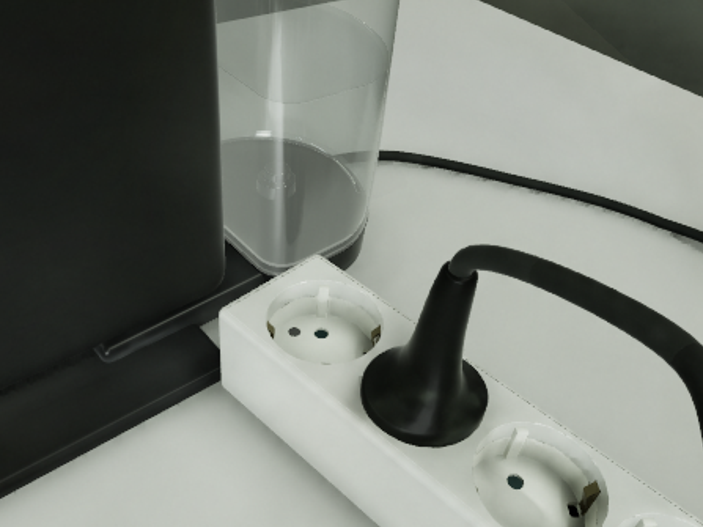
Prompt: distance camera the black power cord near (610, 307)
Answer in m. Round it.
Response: 0.11 meters

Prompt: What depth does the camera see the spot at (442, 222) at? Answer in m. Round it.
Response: 0.33 meters

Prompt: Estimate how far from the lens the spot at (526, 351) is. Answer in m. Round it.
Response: 0.26 meters

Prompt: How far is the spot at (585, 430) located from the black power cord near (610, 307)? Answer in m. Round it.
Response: 0.14 meters

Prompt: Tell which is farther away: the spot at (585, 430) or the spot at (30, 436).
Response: the spot at (585, 430)

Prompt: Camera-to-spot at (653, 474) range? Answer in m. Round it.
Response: 0.22 meters

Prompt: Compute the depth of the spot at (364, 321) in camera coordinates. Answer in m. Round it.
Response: 0.23 meters

